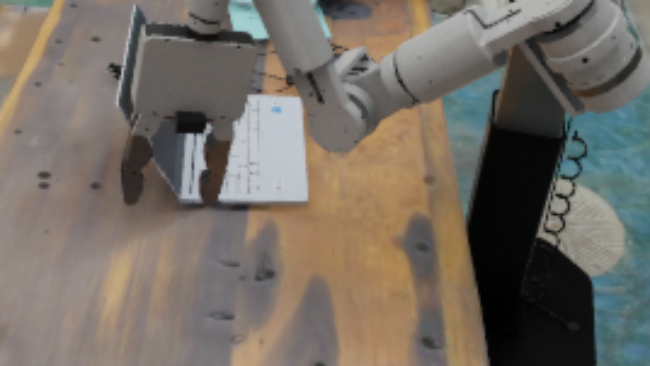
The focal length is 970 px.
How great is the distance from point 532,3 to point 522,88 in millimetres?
489

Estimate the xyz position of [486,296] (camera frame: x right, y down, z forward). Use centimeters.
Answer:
(34.4, 24.4, 204.7)

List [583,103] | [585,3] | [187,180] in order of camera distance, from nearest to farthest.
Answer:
[585,3] < [583,103] < [187,180]

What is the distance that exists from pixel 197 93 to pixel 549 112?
2.283 feet

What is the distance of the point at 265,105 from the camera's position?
6.265ft

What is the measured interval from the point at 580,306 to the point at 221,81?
116.2 cm

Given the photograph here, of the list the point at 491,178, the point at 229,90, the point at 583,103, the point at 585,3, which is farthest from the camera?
the point at 491,178

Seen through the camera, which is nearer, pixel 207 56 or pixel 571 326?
pixel 207 56

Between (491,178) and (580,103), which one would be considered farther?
(491,178)

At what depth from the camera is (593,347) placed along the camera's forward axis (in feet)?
6.804

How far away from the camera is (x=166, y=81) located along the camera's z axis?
1.345 metres

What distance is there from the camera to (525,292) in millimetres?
2193

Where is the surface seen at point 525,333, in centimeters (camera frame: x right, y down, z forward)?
(43.8, 33.0, 209.5)

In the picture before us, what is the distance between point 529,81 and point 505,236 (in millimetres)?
366

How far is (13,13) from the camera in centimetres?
269.6

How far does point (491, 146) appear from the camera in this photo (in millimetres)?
1807

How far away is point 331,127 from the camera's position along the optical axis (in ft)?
4.550

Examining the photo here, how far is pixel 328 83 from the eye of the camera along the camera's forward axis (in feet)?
4.433

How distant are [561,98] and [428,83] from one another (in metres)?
0.185

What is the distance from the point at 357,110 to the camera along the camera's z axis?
4.505 ft

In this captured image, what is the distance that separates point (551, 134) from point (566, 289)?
0.569 meters

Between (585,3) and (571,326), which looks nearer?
(585,3)

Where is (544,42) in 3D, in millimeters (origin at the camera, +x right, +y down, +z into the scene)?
(284, -182, 1232)
